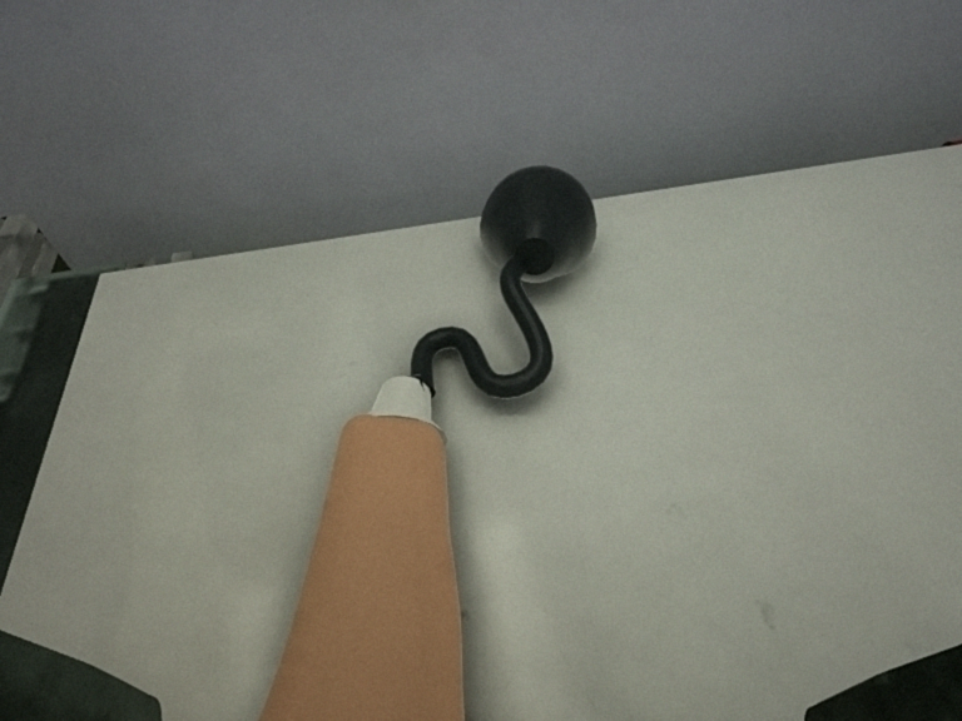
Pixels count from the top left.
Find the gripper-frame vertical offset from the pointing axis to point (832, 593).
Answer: down by 33 millimeters
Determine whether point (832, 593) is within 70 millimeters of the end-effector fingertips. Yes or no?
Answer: no
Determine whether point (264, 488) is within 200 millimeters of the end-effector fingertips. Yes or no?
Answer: yes
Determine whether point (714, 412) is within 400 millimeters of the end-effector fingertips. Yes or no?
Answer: yes
